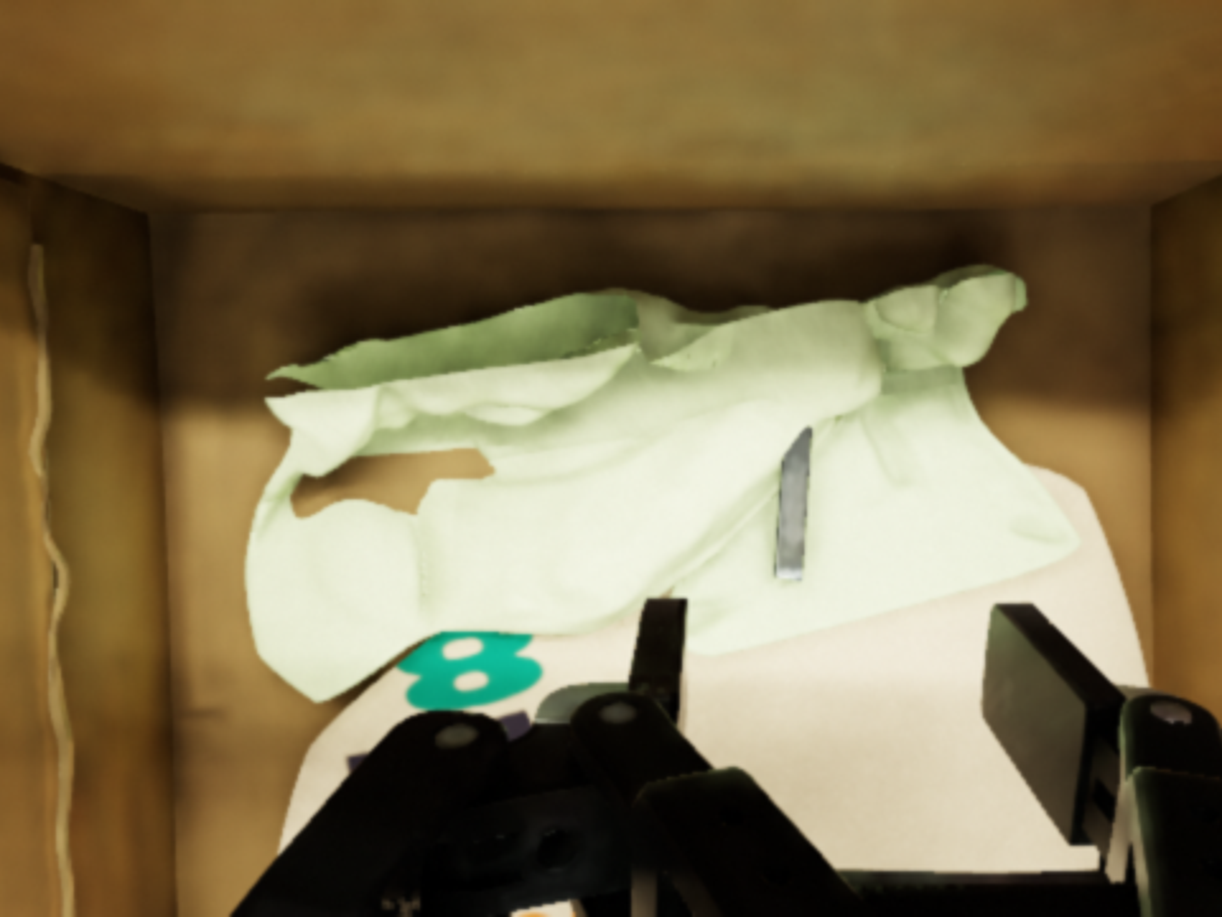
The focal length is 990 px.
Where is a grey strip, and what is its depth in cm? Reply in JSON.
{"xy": [798, 482], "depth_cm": 31.2}
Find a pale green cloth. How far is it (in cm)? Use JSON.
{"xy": [663, 436], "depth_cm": 31.6}
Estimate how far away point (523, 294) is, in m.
0.337
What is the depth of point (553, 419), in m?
0.329
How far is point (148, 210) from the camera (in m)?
0.319
